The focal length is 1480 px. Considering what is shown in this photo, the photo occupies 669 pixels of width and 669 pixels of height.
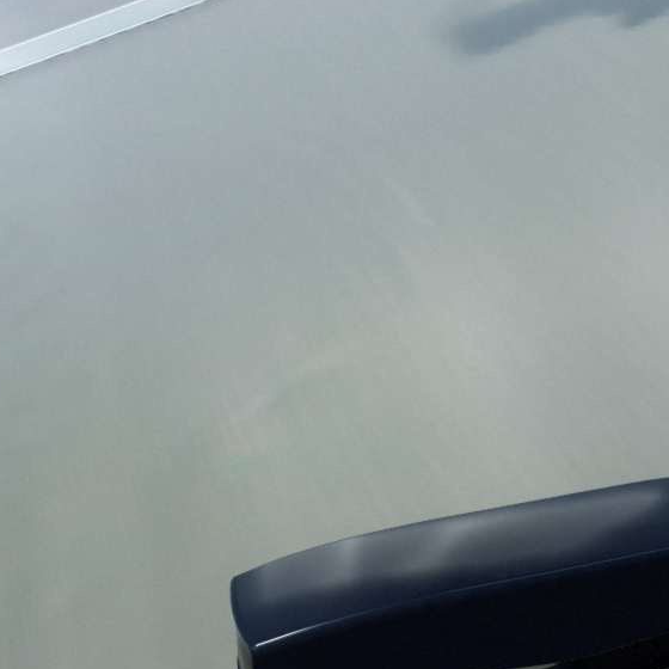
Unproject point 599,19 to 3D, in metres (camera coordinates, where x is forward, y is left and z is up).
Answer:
(0.684, -0.123, 0.147)

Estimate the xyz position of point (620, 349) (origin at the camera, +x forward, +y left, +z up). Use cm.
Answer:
(42.9, -8.4, -0.4)

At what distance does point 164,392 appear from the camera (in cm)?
49.7

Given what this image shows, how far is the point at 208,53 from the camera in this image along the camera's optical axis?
2.746 feet

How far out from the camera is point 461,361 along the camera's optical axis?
1.483 ft

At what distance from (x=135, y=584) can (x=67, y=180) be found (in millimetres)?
353

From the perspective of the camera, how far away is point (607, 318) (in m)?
0.447

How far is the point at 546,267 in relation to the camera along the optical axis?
0.488 meters

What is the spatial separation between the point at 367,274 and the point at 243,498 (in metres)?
0.129

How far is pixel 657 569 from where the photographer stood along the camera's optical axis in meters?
0.281

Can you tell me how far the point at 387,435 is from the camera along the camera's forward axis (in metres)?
0.429

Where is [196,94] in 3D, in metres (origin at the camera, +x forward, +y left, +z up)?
(0.775, 0.071, 0.124)

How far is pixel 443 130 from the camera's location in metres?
0.623

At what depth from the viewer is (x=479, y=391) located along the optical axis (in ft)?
1.423
